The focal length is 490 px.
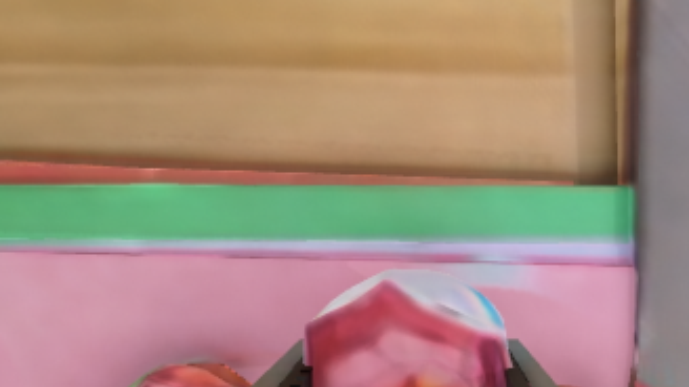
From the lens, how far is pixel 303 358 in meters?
0.102

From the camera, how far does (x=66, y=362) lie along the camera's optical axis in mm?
174

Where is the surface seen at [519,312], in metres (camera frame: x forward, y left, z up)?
(0.147, -0.057, -0.038)

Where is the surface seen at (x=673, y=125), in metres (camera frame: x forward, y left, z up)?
(0.125, -0.094, 0.019)

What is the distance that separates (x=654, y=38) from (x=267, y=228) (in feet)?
0.409

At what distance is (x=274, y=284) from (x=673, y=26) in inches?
5.43

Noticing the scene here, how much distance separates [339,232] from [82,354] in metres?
0.092

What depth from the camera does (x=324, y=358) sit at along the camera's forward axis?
0.312 feet

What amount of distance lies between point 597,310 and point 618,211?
3.2 cm

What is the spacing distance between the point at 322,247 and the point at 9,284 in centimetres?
9.8

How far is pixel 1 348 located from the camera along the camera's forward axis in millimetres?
176

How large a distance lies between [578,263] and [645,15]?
74mm

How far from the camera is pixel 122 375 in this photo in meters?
0.172

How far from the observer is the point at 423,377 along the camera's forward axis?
8.7 centimetres

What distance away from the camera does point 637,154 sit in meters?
0.129

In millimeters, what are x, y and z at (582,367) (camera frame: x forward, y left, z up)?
(147, -79, -57)

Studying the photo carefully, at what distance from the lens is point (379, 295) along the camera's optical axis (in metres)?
0.095

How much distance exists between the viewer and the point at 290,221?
0.510ft
